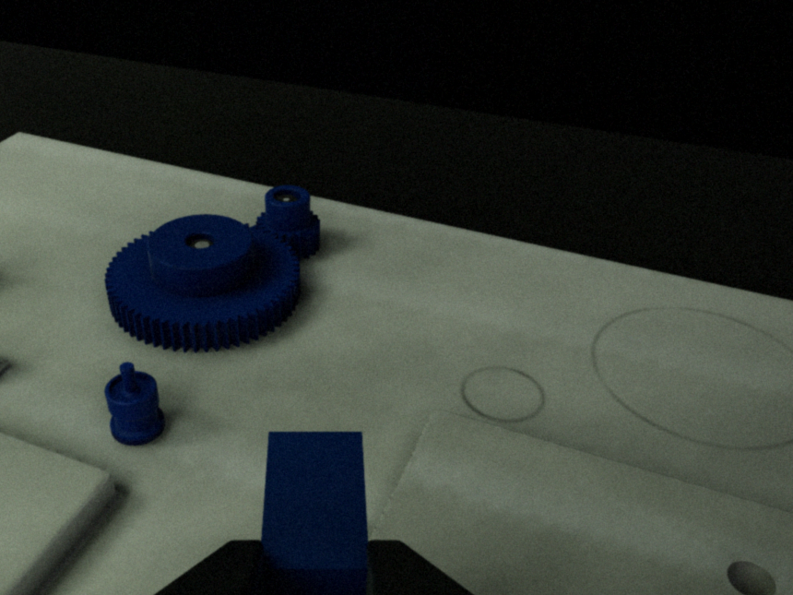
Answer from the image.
Reaching the large blue gear located at (253, 278) means the fingers travel 0.8in to the left, 0.5in up and 6.6in forward.
The off-center distance of the small blue stepped cylinder from the gripper centerline is 1.7in to the left.
To line the gripper up with the blue gear located at (293, 223), it needs to move 0.3in to the left.
